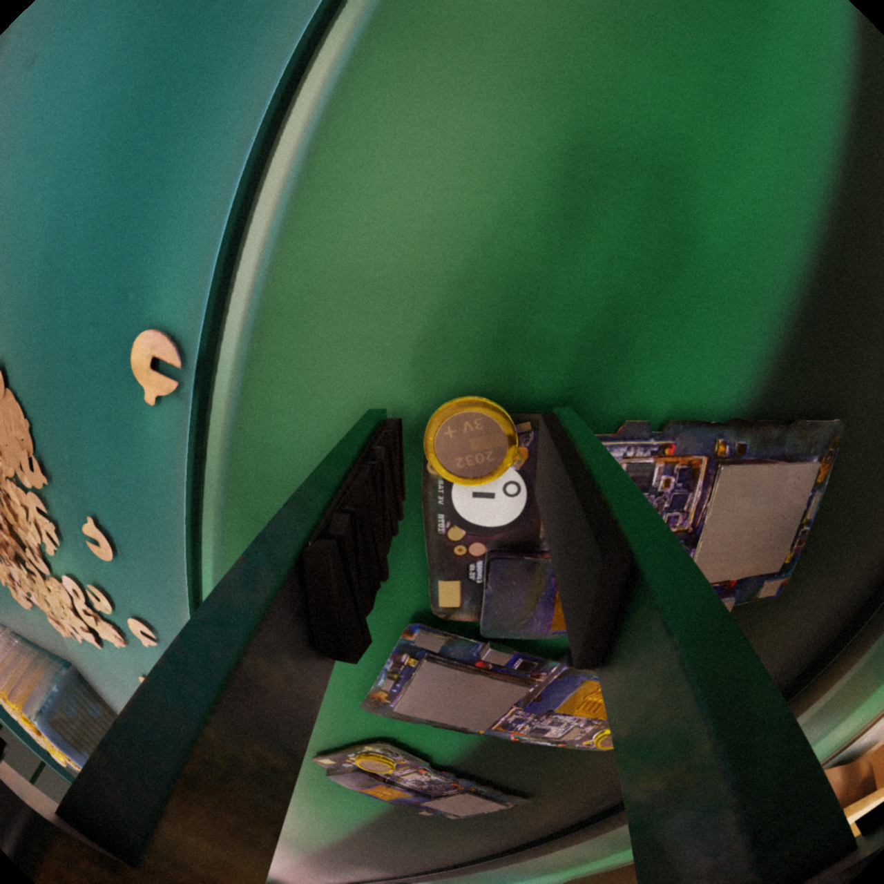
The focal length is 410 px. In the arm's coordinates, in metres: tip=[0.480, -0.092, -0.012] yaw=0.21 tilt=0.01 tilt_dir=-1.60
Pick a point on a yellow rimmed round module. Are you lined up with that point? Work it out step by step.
Yellow rimmed round module: pixel (476, 434)
Where the gripper would land: (470, 444)
Gap right in the picture ≈ 0.002 m
Gap up in the picture ≈ 0.003 m
Picture right, in the arm's axes = (cos(yaw), sin(yaw)) = (cos(0.21), sin(0.21)) = (0.978, 0.208)
Picture up, in the arm's axes = (-sin(yaw), cos(yaw)) = (-0.208, 0.978)
Move = gap right · picture right + gap up · picture up = 0.002 · (0.978, 0.208) + 0.003 · (-0.208, 0.978) = (0.001, 0.003) m
Goal = tip + move = (0.480, -0.092) + (0.001, 0.003) = (0.481, -0.089) m
Distance to move = √(0.001² + 0.003²) = 0.003 m
Lined up (within 0.02 m)? 0.003 < 0.02, so yes
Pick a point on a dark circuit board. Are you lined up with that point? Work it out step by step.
Dark circuit board: pixel (456, 691)
Where the gripper would land: (470, 444)
Gap right in the picture ≈ -0.005 m
Gap up in the picture ≈ -0.096 m
Picture right, in the arm's axes = (cos(yaw), sin(yaw)) = (cos(0.21), sin(0.21)) = (0.978, 0.208)
Picture up, in the arm's axes = (-sin(yaw), cos(yaw)) = (-0.208, 0.978)
Move = gap right · picture right + gap up · picture up = -0.005 · (0.978, 0.208) + (-0.096) · (-0.208, 0.978) = (0.015, -0.095) m
Goal = tip + move = (0.480, -0.092) + (0.015, -0.095) = (0.495, -0.187) m
Distance to move = √(0.015² + (-0.095)²) = 0.096 m
Lined up (within 0.02 m)? 0.096 ≥ 0.02, so no
